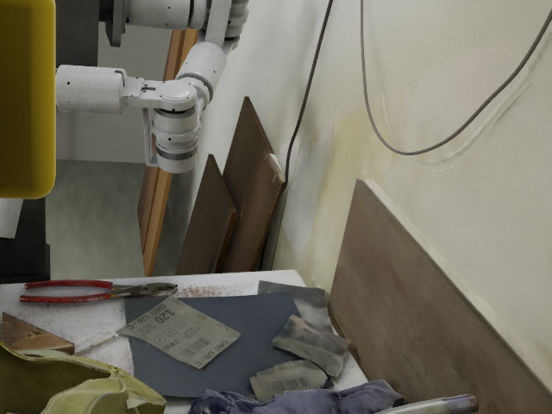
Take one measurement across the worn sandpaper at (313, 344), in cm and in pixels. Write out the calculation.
Real size ~ 11.2 cm
Opposite edges: (282, 329), (343, 359)
Size in the image = sqrt((343 - 282)**2 + (359 - 329)**2) = 68 px
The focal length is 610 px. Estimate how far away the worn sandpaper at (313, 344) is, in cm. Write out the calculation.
Depth = focal length * real size / size in the image = 610 * 11.2 / 68 = 100.5 cm
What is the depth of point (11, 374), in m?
0.758
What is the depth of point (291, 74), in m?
1.392
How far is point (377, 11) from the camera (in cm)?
98.0
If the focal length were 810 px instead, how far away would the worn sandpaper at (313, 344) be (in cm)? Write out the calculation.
Depth = focal length * real size / size in the image = 810 * 11.2 / 68 = 133.4 cm
